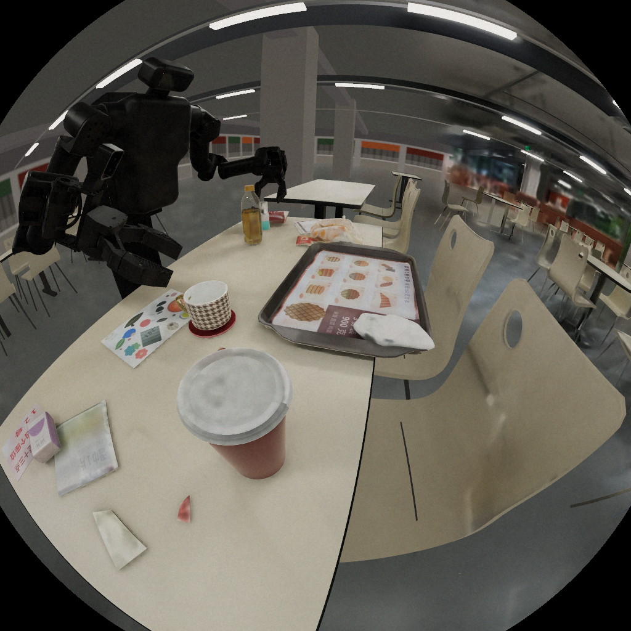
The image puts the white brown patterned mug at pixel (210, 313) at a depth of 38.3 centimeters.
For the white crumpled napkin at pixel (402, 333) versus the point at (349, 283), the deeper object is the point at (349, 283).
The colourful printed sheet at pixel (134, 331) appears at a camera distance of 40.4 centimeters.
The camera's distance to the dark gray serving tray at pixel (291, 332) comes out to 38.6 centimeters.
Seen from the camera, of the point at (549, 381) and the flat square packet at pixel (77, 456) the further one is the point at (549, 381).
